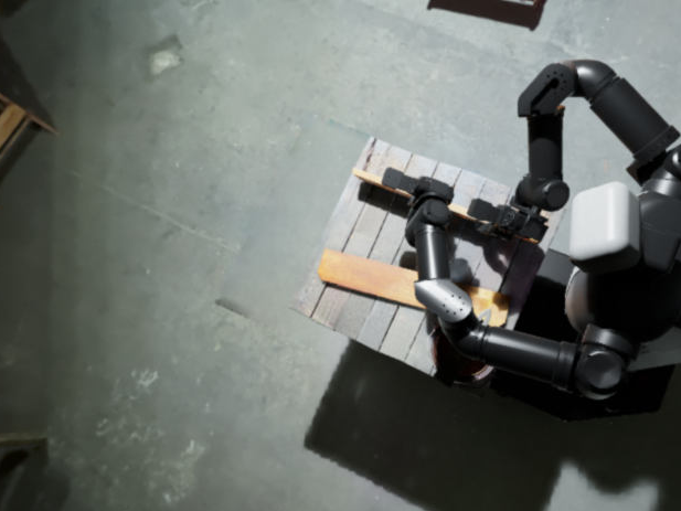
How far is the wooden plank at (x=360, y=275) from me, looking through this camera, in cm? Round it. 171 cm.
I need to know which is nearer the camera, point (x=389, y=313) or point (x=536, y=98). Point (x=536, y=98).
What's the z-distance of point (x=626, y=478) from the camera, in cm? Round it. 217 cm.
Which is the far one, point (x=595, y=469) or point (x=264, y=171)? Point (x=264, y=171).
